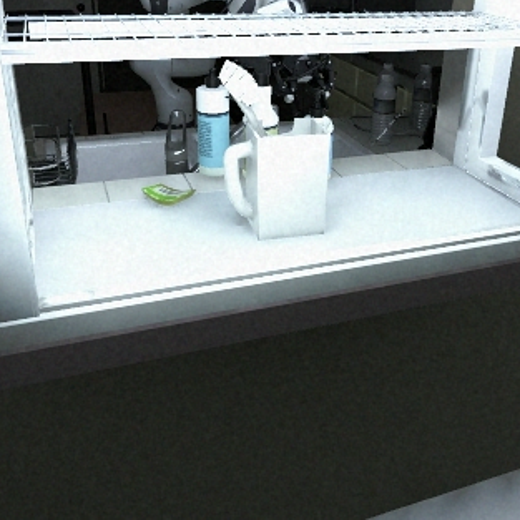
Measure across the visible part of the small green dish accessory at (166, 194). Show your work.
Real span: about 7.9 cm
Edges: (143, 191), (187, 198)
Apparent span = sqrt((187 - 143)^2 + (198 - 191)^2) = 45 px
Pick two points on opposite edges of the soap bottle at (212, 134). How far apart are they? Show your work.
Real span: about 17.6 cm
Edges: (212, 88), (212, 176)
Apparent span = 176 - 88 = 88 px
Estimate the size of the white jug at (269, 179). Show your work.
Real span: about 16.3 cm
Edges: (224, 179), (326, 179)
Apparent span = 326 - 224 = 102 px
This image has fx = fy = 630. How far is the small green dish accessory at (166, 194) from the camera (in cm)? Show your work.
Distance from the camera = focal length * real span / apparent span = 630 * 7.9 / 45 = 110.6 cm
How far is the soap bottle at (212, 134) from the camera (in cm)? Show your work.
Distance from the camera = focal length * real span / apparent span = 630 * 17.6 / 88 = 126.0 cm
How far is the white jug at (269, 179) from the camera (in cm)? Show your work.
Distance from the camera = focal length * real span / apparent span = 630 * 16.3 / 102 = 100.7 cm
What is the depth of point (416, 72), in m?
2.756
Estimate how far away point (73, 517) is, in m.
1.371
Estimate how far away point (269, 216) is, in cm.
101.4
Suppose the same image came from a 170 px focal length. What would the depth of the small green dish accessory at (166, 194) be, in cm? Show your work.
Distance from the camera = focal length * real span / apparent span = 170 * 7.9 / 45 = 29.8 cm
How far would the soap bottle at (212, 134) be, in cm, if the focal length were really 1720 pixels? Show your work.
Distance from the camera = focal length * real span / apparent span = 1720 * 17.6 / 88 = 344.0 cm
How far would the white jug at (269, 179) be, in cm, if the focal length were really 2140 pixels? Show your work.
Distance from the camera = focal length * real span / apparent span = 2140 * 16.3 / 102 = 342.0 cm
